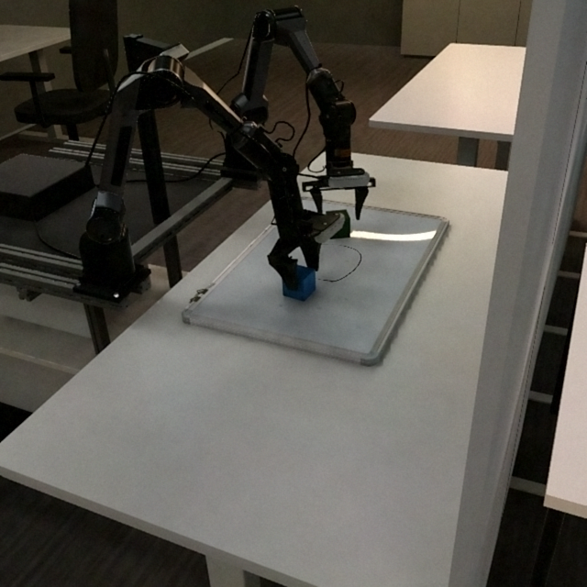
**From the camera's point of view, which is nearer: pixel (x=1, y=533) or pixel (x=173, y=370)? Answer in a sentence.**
Measured from the camera, the closer of pixel (x=1, y=533) and pixel (x=173, y=370) is pixel (x=173, y=370).

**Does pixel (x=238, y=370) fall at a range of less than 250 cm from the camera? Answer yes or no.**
Yes

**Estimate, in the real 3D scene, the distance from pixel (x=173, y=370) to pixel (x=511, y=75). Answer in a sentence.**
The estimated distance from pixel (x=511, y=75) to pixel (x=173, y=370) is 216 cm.

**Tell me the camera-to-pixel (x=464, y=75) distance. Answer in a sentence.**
The z-distance from the camera to pixel (x=464, y=75) is 274 cm.

